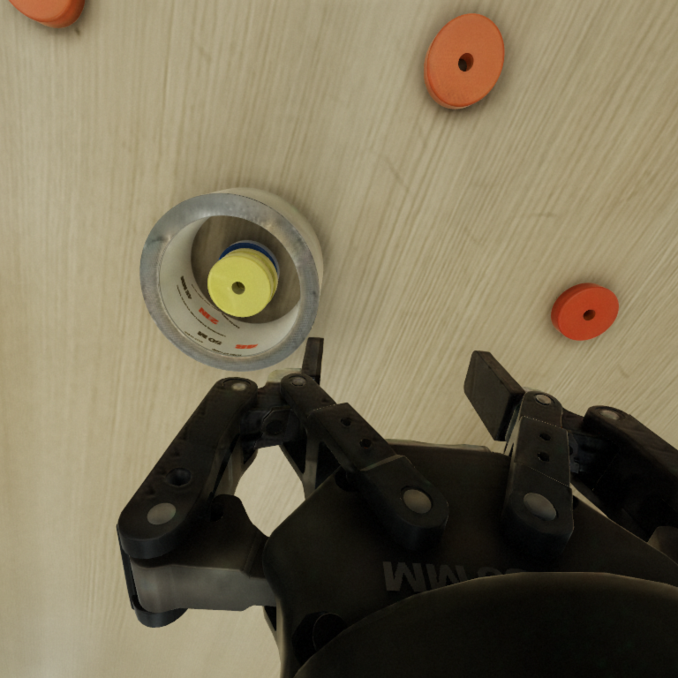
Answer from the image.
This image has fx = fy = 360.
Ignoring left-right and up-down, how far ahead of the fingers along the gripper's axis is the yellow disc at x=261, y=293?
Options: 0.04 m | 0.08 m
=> 0.04 m
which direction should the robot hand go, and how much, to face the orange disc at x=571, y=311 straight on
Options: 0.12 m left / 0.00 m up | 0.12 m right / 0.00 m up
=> 0.12 m right / 0.00 m up
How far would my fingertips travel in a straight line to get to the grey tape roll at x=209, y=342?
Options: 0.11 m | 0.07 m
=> 0.11 m
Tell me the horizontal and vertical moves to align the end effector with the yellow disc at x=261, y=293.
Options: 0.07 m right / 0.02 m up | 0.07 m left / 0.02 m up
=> 0.07 m left / 0.02 m up
